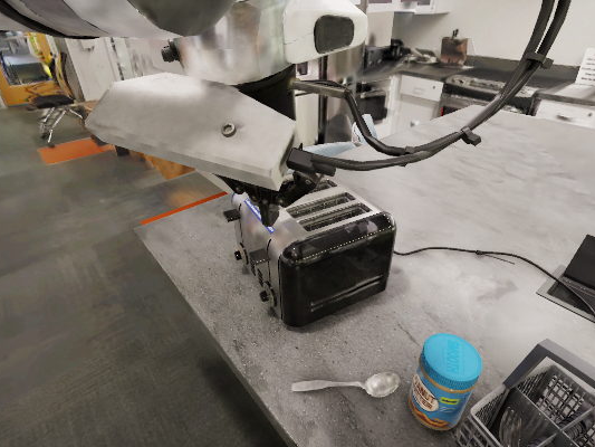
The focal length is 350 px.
how much further back is the black outlet lid at pixel (589,263) compared to the silver spoon at pixel (375,389)
[inches] Leave out the unit.
=> 7.6
how much further back is pixel (93,418) compared to the blue jar at pixel (431,400)
[inches] Leave out the unit.
=> 39.3
how much further back is pixel (466,176) compared to pixel (358,121)
[inches] Leave out the unit.
=> 37.2
